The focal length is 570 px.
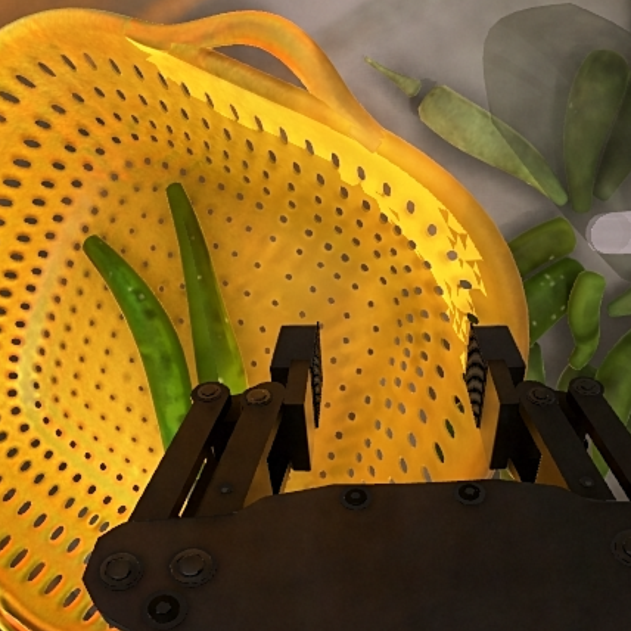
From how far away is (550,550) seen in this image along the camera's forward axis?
67mm

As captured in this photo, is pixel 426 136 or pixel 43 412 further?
pixel 43 412

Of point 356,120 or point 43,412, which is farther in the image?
point 43,412

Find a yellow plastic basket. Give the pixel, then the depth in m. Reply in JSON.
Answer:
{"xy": [465, 457], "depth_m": 0.160}

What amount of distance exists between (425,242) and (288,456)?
0.308 ft

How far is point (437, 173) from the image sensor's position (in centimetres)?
14.2

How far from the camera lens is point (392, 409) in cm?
21.9

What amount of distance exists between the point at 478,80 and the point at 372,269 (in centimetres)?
9.1

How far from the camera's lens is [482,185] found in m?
0.22

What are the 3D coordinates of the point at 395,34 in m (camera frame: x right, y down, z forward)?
(0.033, -0.118, 0.217)

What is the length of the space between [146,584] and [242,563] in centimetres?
1.3

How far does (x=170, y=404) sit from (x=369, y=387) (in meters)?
0.08

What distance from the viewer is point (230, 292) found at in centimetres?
23.9

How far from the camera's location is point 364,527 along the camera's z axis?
0.07m

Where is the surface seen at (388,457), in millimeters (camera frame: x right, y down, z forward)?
(27, 54, 210)

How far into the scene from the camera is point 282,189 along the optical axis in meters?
0.21

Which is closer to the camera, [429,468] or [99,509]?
[429,468]

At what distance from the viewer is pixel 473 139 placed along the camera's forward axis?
0.20 metres
